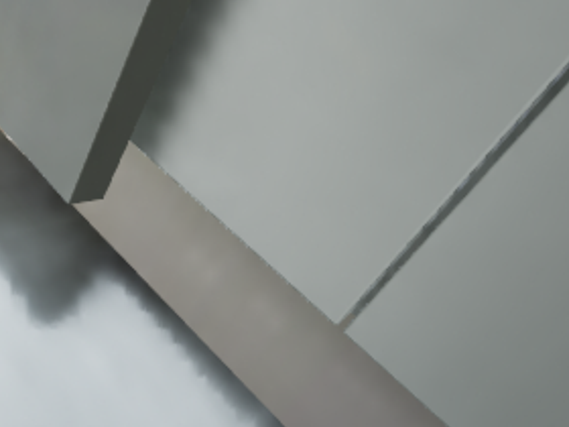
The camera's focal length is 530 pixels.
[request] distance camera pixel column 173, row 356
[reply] ~29.0 cm
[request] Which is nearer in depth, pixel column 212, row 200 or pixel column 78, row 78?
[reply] pixel column 78, row 78
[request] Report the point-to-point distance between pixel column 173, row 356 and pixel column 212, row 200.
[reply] ~10.8 cm
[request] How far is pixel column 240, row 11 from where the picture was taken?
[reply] ~21.1 cm
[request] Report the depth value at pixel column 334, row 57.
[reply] ~19.8 cm
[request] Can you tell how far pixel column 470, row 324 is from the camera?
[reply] ~19.5 cm
